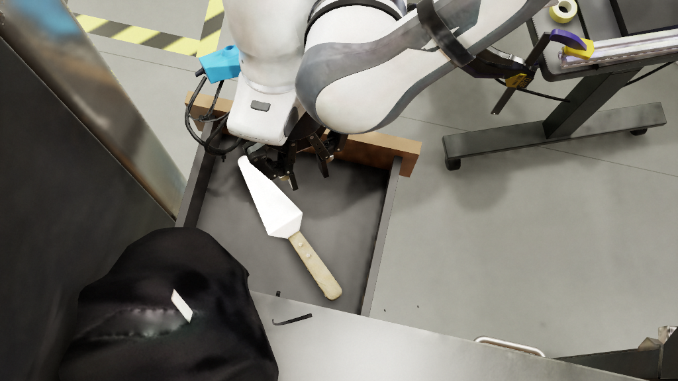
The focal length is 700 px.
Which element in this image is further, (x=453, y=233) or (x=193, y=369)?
(x=453, y=233)

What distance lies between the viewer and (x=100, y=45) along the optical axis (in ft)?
6.224

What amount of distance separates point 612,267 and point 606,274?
25 mm

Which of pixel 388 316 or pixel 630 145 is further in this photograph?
pixel 630 145

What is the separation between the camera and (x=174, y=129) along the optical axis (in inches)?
72.37

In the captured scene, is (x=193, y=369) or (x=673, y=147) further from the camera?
(x=673, y=147)

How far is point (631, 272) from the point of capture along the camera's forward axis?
1.766 meters

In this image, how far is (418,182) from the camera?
181.6cm

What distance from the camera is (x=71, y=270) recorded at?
80.1cm

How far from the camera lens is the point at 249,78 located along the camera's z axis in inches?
28.50

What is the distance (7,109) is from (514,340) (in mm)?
1408

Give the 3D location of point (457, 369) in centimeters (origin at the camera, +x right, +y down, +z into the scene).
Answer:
(14.6, 22.0, 85.4)

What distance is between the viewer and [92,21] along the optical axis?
6.281 feet

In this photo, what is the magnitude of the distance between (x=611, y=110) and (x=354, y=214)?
1.034 m

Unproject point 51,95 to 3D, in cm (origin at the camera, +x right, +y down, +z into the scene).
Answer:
(-26.8, -8.9, 64.9)

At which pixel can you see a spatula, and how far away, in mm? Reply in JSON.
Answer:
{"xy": [269, 209], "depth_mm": 1039}

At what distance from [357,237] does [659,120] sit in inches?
44.06

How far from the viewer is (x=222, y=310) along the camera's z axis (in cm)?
81.4
